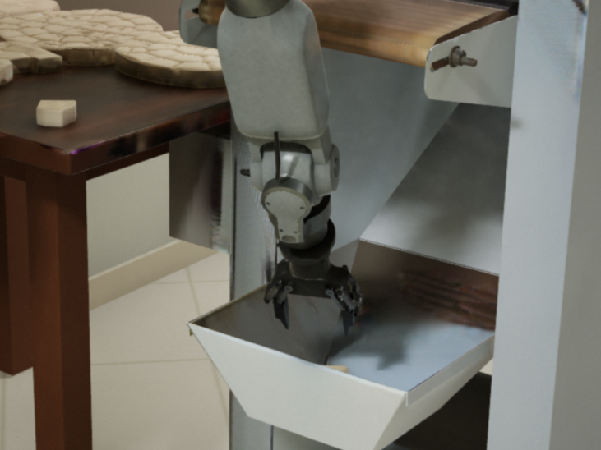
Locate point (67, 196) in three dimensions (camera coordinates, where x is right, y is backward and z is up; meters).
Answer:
(-0.319, -2.154, 0.039)

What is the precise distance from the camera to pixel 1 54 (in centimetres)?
228.2

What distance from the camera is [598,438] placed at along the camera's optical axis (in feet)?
6.878

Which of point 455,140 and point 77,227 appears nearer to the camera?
point 77,227

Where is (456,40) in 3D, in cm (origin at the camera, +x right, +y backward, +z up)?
(17.2, -172.5, 20.3)

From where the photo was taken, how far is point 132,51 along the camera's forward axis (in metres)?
2.298

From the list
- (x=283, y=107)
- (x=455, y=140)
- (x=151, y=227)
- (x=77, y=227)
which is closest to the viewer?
(x=283, y=107)

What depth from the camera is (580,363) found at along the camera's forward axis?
6.524ft

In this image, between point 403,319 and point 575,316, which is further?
point 403,319

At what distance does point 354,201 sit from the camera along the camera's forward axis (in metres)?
2.283

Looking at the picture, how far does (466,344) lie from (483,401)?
0.250 metres

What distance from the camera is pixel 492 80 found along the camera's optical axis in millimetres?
1813

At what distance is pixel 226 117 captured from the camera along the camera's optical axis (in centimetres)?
216.7

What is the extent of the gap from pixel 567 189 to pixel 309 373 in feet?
1.255

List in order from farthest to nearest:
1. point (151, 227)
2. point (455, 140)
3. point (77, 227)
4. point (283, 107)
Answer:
1. point (151, 227)
2. point (455, 140)
3. point (77, 227)
4. point (283, 107)

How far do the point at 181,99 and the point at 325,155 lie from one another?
46.6 centimetres

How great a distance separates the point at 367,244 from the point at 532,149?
1.595 ft

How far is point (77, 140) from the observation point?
196.8cm

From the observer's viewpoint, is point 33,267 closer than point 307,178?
No

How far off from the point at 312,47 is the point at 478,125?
81.3cm

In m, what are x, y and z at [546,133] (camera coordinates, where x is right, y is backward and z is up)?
(0.290, -1.850, 0.108)

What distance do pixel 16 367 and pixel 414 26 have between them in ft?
5.766

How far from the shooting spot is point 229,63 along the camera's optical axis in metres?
1.641
